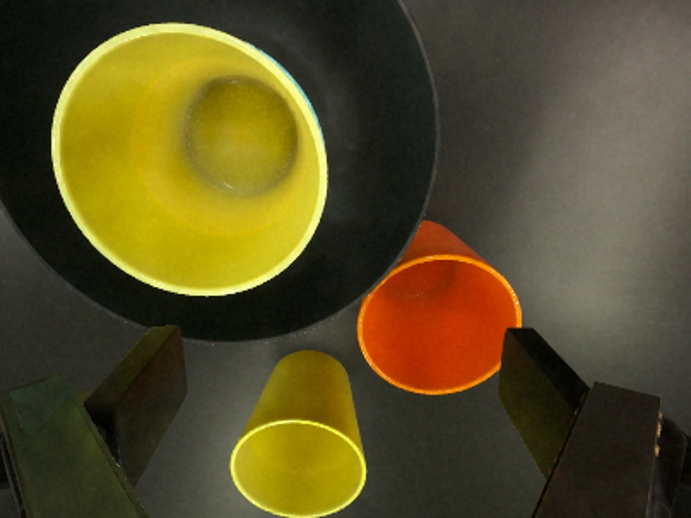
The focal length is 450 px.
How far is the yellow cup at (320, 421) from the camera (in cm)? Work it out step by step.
Physical size: about 9.7 cm
Endpoints: (275, 514), (346, 371)
Apparent size = sqrt((346 - 275)^2 + (514 - 371)^2) = 160 px
Depth = focal length * physical size / apparent size = 450 * 9.7 / 160 = 27.3 cm
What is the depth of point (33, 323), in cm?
31.9
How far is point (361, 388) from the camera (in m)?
0.34
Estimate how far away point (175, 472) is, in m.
0.38
